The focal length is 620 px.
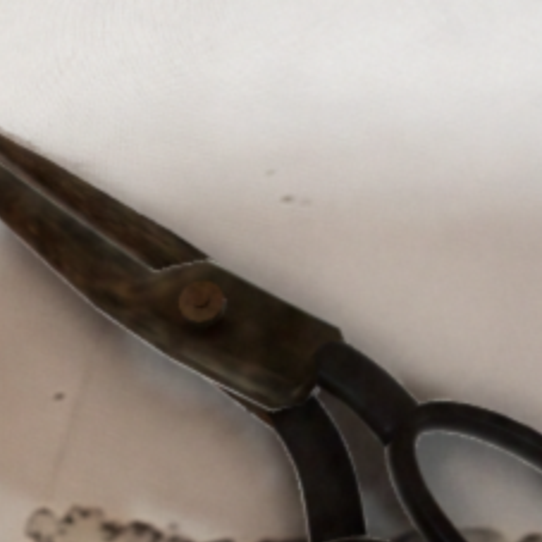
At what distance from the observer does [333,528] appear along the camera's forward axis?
125 millimetres

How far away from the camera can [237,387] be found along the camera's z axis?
142 mm

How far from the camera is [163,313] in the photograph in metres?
0.151

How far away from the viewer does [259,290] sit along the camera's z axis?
0.500ft

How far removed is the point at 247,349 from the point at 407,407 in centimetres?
3.9

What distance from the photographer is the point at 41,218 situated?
171 millimetres

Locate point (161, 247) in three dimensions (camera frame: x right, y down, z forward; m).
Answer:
(-0.030, -0.006, 0.168)

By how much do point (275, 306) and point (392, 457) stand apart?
0.045 meters

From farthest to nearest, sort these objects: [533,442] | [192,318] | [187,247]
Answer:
[187,247], [192,318], [533,442]

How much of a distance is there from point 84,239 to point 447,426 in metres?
0.106

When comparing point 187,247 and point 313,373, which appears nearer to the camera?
point 313,373

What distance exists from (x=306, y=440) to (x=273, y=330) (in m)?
0.027

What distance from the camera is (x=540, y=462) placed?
126 millimetres

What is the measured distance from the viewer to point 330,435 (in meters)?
0.137

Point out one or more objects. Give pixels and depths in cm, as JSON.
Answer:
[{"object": "dark metal scissors", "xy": [196, 290], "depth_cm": 14.8}]

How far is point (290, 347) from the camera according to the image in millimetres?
144

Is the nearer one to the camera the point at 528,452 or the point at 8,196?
the point at 528,452

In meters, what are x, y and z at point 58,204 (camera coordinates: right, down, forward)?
(-0.064, -0.019, 0.179)
